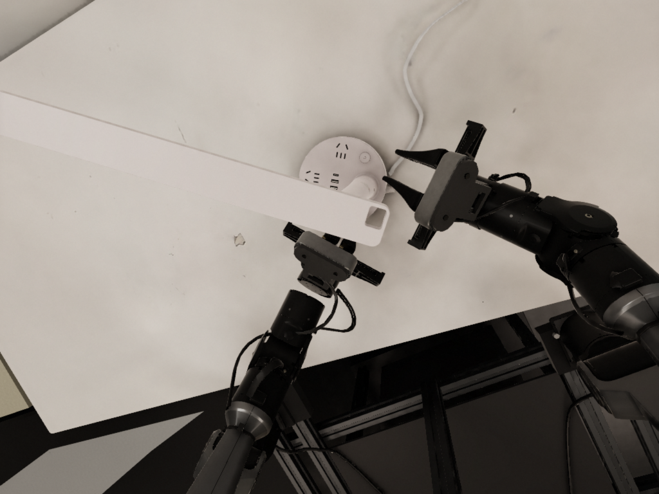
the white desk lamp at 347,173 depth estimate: 0.578 m
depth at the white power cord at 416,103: 0.545 m
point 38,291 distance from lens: 0.772 m
